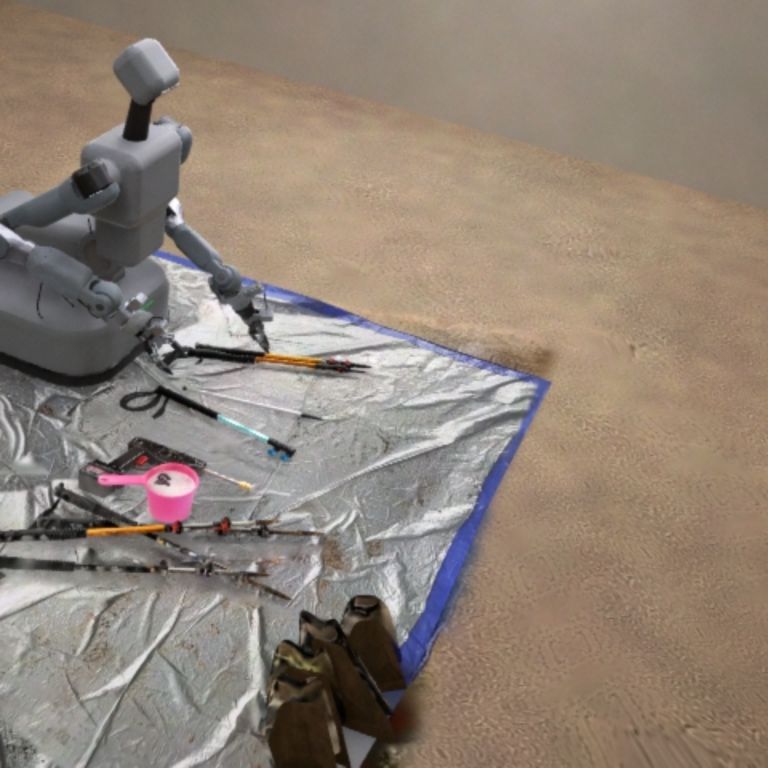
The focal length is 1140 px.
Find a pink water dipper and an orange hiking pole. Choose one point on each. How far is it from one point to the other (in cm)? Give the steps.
Pink water dipper: at (165, 511), depth ≈ 310.8 cm
Orange hiking pole: at (40, 536), depth ≈ 298.3 cm
Difference in the image plane ≈ 31.3 cm
Depth difference = 310.8 - 298.3 = 12.5 cm
Total distance = √(difference in the image plane² + depth difference²) = √(31.3² + 12.5²) = 33.7 cm
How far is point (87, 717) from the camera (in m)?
2.581
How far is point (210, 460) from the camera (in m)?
3.397
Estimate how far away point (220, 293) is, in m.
3.727
